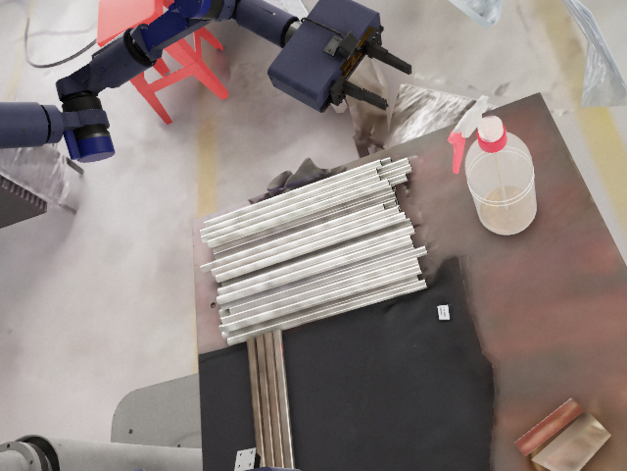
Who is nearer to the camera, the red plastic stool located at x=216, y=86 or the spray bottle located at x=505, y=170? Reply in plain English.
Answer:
The spray bottle is the nearer one.
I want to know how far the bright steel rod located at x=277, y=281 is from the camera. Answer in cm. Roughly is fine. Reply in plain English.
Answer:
The bright steel rod located at x=277, y=281 sits about 93 centimeters away.
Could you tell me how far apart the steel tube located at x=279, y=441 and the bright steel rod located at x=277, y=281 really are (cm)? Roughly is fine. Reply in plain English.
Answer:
Approximately 25 centimeters.
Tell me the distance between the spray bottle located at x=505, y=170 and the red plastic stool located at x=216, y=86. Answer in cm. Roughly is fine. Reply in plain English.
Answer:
Approximately 170 centimeters.
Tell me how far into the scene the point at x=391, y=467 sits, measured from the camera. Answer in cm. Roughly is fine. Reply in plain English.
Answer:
It's 77 centimeters away.
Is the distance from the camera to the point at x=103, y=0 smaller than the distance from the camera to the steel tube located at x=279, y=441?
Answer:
no
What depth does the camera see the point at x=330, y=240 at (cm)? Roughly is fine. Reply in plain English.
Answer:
Roughly 92 centimeters.
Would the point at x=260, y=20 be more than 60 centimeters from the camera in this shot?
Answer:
yes
